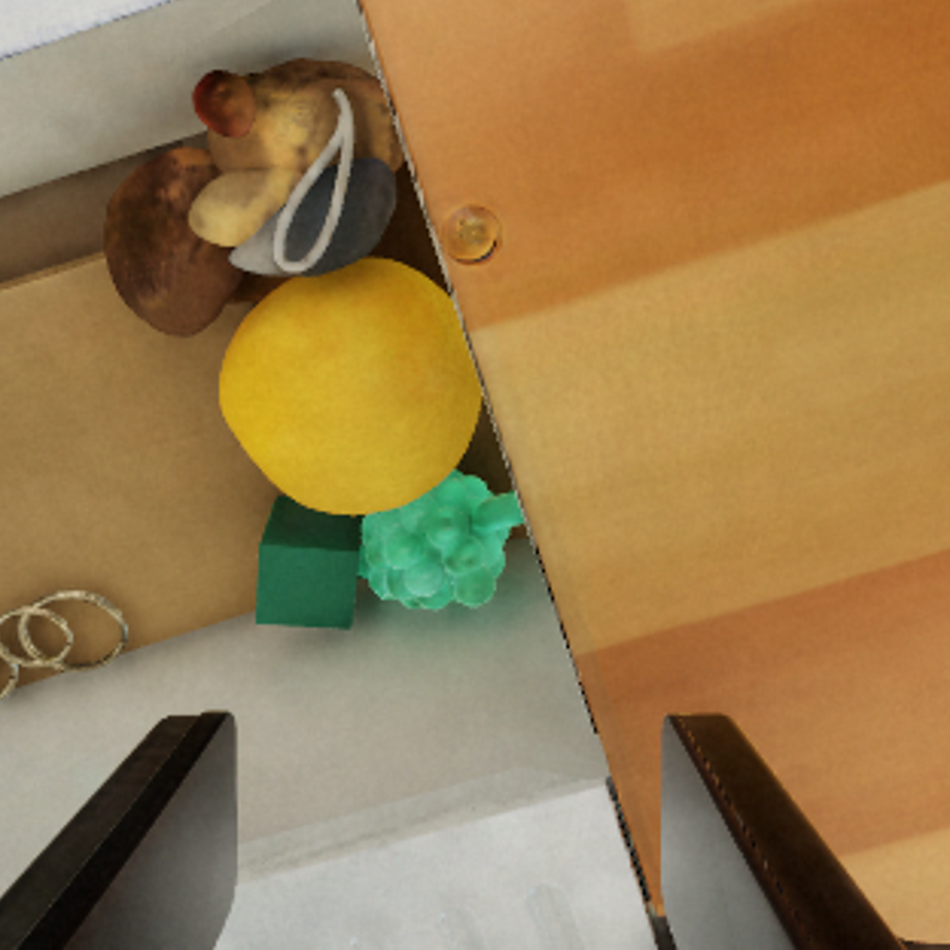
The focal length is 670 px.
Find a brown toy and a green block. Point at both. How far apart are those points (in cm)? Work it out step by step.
Brown toy: pixel (312, 178), depth ≈ 13.6 cm
Green block: pixel (296, 540), depth ≈ 19.8 cm
Difference in the image plane ≈ 8.9 cm
Depth difference = 19.8 − 13.6 = 6.2 cm
Distance = √(difference in the image plane² + depth difference²) = √(8.9² + 6.2²) = 10.8 cm
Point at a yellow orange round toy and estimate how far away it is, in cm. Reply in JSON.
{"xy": [342, 421], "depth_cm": 14.2}
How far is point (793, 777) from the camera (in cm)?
12.6
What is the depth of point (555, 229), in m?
0.10
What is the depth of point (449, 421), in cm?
15.2
